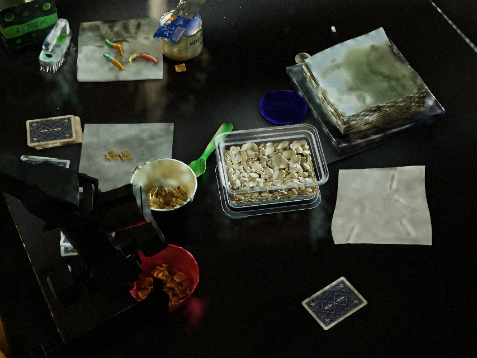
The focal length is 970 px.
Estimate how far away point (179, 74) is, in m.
1.89
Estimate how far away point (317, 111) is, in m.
1.77
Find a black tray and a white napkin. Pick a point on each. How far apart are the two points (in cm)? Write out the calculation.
Black tray: at (349, 142), depth ≈ 172.5 cm
White napkin: at (374, 203), depth ≈ 168.2 cm
Offset in the image plane ≈ 11.4 cm
Depth offset = 172.5 - 168.2 = 4.3 cm
Total distance = √(offset in the image plane² + depth offset²) = √(11.4² + 4.3²) = 12.2 cm
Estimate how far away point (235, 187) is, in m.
1.66
